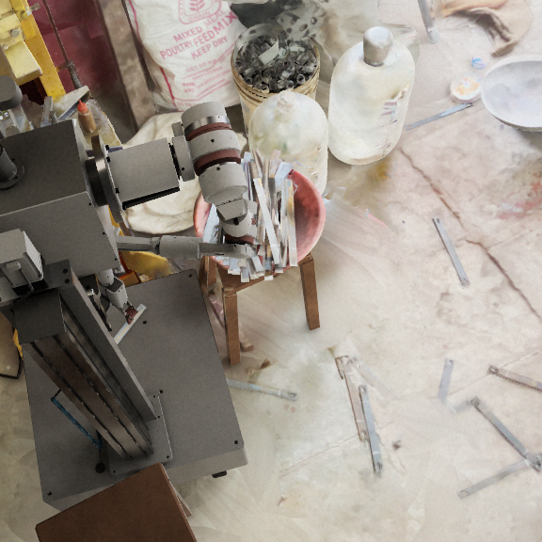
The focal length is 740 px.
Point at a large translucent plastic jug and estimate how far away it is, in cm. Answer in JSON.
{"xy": [355, 125], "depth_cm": 257.8}
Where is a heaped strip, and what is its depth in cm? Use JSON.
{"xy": [278, 170], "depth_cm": 216.0}
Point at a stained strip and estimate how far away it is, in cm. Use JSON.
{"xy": [288, 184], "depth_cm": 212.2}
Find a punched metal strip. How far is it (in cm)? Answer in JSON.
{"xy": [374, 443], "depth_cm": 230.9}
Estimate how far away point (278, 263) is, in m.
2.020
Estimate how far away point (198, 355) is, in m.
2.112
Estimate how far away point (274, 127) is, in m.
2.413
